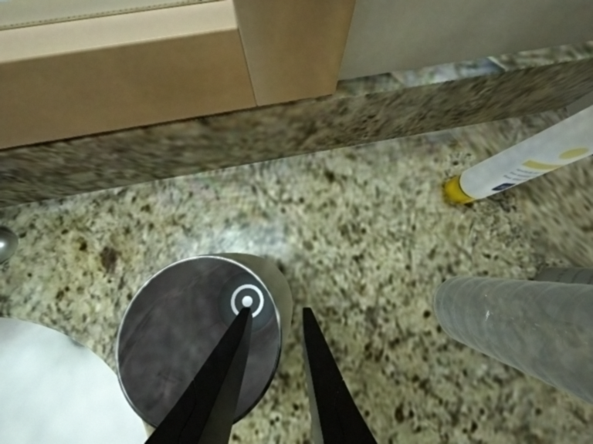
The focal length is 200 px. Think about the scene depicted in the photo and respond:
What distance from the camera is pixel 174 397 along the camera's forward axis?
10.6cm

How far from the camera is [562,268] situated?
196 mm

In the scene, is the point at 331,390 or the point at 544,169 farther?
the point at 544,169

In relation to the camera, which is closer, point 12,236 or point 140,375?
point 140,375

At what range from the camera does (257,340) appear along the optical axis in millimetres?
179

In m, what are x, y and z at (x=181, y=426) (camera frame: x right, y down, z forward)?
(-0.034, 0.060, 0.059)

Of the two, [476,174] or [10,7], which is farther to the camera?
[476,174]

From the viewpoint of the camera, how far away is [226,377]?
0.07 meters

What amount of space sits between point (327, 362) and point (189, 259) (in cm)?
8.0

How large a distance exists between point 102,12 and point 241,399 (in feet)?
0.68

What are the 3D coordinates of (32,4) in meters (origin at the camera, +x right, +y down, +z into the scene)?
(-0.122, -0.101, 0.093)

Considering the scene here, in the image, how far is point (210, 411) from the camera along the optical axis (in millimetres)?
62

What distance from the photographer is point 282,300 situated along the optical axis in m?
0.12

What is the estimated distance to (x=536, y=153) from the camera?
139mm

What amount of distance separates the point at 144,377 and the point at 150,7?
0.616ft

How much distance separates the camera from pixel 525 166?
0.15 metres

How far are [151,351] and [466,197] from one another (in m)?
0.29
